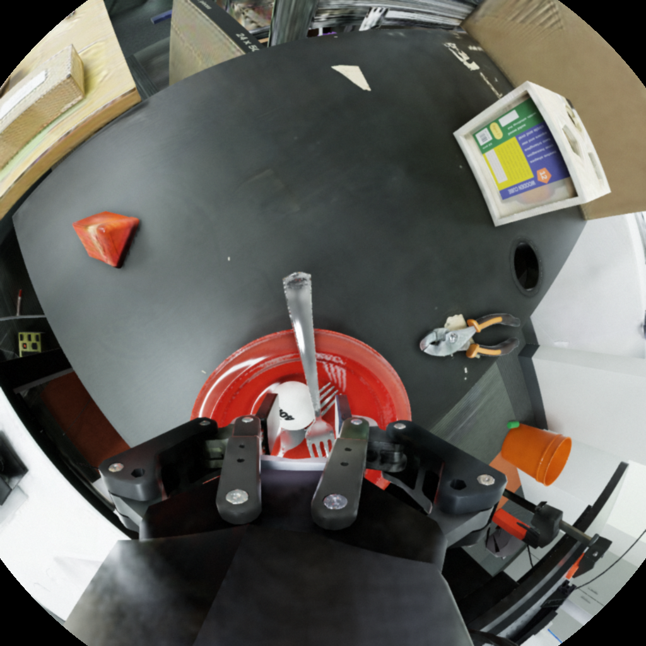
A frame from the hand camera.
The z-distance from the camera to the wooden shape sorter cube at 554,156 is 17.5 cm.
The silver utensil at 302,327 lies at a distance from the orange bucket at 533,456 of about 165.3 cm.
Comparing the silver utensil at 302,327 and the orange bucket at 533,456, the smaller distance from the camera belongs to the silver utensil.
